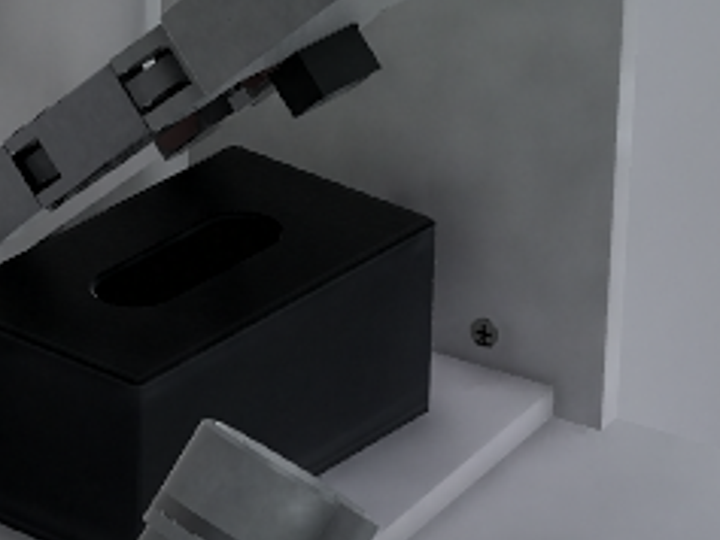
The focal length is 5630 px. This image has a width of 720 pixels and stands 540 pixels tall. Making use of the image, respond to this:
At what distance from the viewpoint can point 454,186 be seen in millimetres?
2559

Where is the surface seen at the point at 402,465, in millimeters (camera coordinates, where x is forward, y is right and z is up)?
(2505, 19, -87)

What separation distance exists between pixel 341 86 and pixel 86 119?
4.32 inches

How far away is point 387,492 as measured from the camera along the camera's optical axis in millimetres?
2483

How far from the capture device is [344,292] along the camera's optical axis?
2464mm

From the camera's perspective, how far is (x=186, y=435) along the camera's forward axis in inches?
94.51

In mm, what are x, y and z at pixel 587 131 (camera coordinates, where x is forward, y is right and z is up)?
(2510, 102, 62)

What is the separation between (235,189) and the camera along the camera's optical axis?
252.8 centimetres

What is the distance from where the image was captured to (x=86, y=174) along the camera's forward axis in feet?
7.889

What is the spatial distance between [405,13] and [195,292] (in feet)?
0.603

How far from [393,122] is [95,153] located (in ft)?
0.687

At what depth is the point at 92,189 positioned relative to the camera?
2.573 metres

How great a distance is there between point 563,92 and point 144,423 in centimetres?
26.9

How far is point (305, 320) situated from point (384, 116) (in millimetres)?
153

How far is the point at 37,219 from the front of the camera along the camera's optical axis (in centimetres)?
246.0

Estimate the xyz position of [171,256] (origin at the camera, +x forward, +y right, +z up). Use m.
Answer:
(2.552, -0.085, 0.006)

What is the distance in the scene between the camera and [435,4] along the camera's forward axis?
2.525 meters
